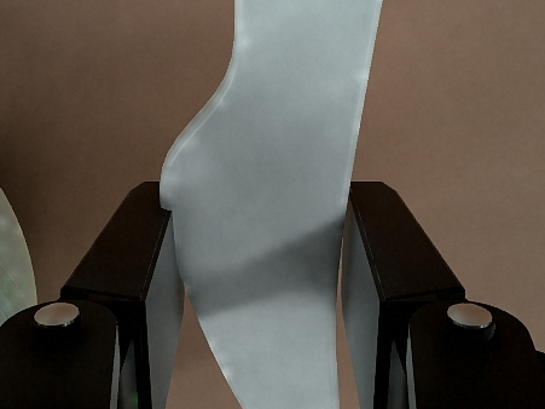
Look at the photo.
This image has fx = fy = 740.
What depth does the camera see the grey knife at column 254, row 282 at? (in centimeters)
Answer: approximately 11.6 centimetres
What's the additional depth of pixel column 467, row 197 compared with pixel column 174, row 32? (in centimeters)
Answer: approximately 5.1 centimetres
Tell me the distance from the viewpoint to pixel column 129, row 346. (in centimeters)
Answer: approximately 8.3 centimetres
